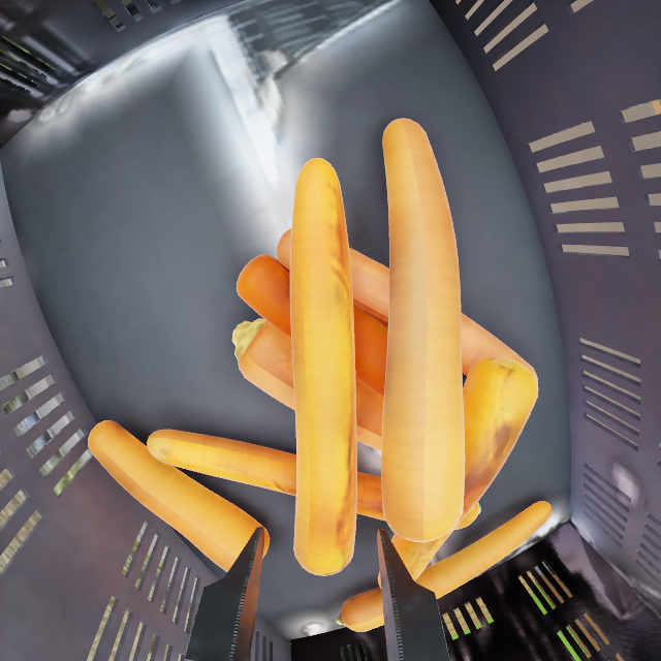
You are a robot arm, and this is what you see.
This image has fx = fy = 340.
Operator: More than 10 mm wide: is that true of the orange carrot located at (336, 441)? (yes/no)
Robot: Yes
Operator: Estimate the distance between the camera and the orange carrot located at (336, 441). In mm, please. Digits only.
Robot: 148
